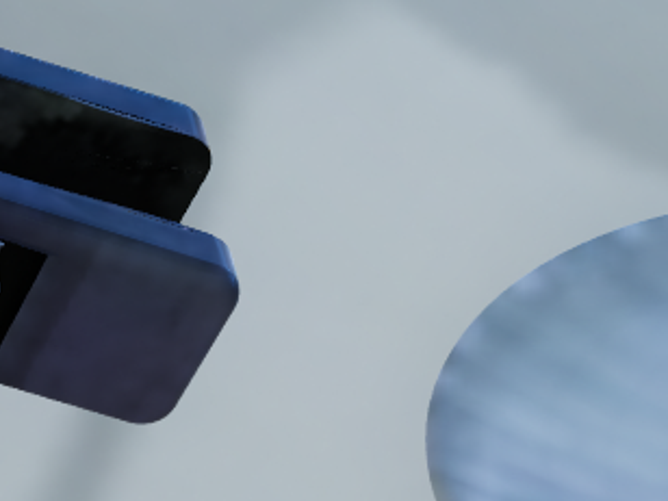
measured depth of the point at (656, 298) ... 0.57 metres
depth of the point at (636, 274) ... 0.57 metres
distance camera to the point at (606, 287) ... 0.57 metres
